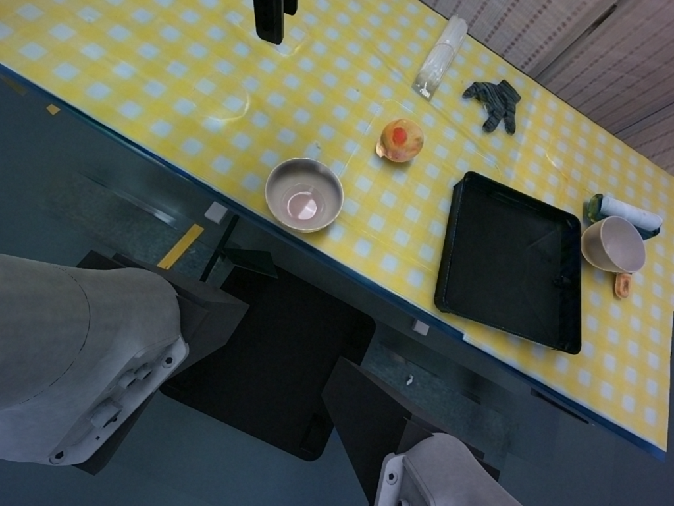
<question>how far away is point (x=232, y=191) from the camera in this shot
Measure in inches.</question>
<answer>15.4 inches</answer>
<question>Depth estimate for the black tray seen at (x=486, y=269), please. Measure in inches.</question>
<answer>18.2 inches</answer>
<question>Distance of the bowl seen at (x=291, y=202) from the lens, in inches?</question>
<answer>15.9 inches</answer>
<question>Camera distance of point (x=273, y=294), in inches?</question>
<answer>39.4 inches</answer>
